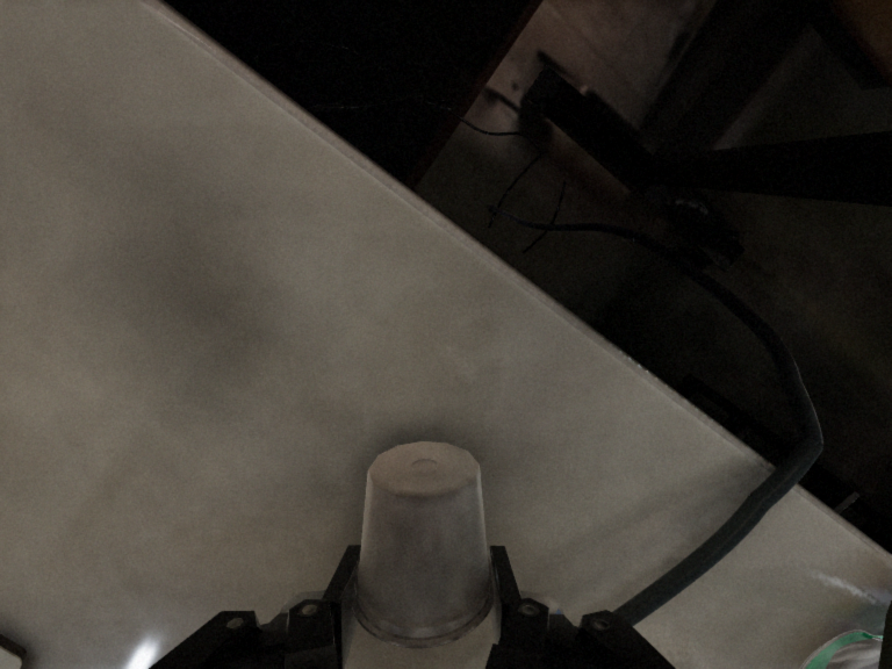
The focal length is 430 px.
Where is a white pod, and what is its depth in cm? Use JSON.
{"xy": [409, 506], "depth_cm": 12.5}
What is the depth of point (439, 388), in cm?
16.5
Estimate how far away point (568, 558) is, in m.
0.207
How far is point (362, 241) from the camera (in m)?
0.142
